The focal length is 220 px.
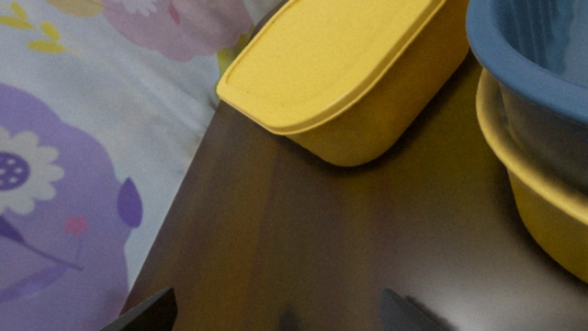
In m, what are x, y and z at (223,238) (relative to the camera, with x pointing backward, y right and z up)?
(-0.222, -0.070, -0.072)

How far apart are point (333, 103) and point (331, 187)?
0.258 ft

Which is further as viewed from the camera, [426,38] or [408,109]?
[408,109]

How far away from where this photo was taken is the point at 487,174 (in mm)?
116

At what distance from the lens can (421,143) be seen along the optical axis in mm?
148

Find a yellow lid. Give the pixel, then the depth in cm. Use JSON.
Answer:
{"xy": [314, 55], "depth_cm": 16.4}

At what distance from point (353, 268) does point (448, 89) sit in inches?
5.42

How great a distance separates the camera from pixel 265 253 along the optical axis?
0.588 ft

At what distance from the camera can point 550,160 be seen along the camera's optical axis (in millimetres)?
49

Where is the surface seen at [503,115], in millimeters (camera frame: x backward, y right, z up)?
(-73, 68, 16)

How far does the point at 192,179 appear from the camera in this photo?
351 mm

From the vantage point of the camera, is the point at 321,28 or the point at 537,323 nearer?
the point at 537,323

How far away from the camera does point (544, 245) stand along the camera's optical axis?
0.269 feet

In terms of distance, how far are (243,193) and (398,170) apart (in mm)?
158

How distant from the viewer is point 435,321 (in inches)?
3.88

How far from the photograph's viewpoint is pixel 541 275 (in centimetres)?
8.7

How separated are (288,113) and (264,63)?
0.394 feet

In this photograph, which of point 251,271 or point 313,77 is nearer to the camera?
point 313,77
